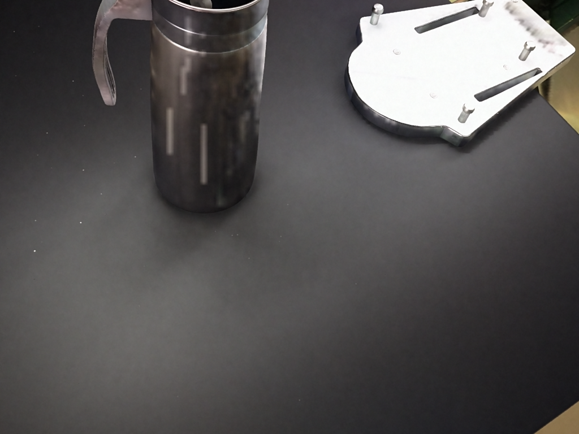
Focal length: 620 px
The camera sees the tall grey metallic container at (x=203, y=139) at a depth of 47.9 centimeters.
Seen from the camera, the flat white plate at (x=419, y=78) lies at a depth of 66.8 centimeters.
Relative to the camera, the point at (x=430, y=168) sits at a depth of 63.4 centimeters.
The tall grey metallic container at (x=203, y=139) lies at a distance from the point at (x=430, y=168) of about 26.1 centimeters.
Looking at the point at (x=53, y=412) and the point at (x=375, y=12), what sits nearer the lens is the point at (x=53, y=412).
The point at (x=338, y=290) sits 54.9 centimeters from the camera.
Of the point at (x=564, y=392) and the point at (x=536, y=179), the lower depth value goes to the point at (x=564, y=392).
